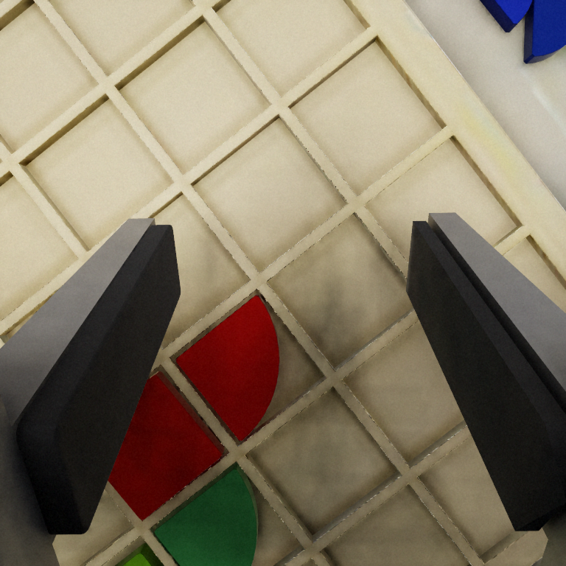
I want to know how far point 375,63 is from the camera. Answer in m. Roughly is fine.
About 0.12 m
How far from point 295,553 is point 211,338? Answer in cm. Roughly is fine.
About 6 cm
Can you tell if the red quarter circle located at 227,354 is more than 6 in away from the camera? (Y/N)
N
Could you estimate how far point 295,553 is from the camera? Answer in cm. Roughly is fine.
About 12 cm
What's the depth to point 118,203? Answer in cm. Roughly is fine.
About 12 cm
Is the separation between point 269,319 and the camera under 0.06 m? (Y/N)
N
